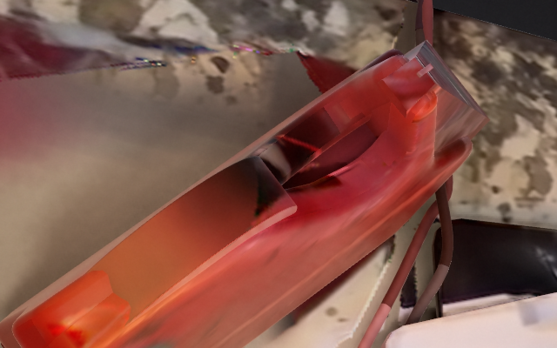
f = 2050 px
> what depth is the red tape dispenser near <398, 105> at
589 millimetres
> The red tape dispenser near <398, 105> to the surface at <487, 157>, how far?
108 millimetres
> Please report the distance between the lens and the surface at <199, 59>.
680 millimetres
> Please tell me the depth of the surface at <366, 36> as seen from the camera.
695 millimetres
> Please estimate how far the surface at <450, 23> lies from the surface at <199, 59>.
89 millimetres
